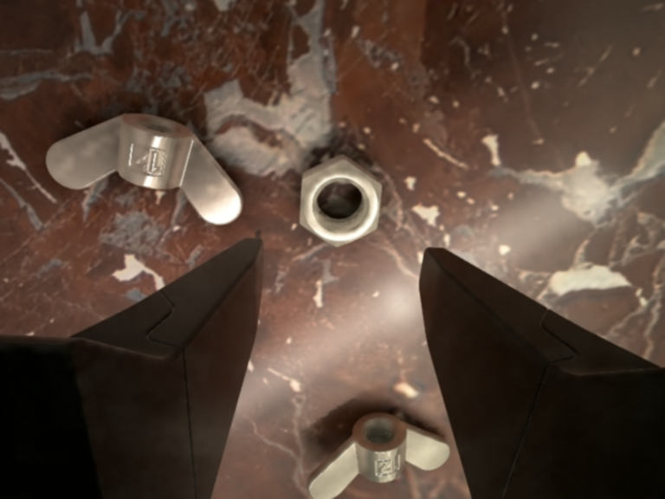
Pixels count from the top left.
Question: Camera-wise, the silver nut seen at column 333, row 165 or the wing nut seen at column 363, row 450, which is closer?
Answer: silver nut

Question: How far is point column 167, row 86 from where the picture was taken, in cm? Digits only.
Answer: 14.6

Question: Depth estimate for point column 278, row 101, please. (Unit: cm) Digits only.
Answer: 14.8

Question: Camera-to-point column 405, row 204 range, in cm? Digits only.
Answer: 16.0

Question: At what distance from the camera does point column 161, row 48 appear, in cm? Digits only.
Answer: 14.3

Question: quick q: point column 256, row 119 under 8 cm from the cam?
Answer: no

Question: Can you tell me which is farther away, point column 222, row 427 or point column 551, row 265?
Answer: point column 551, row 265

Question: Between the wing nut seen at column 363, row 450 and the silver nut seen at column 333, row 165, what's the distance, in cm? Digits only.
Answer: 9.7

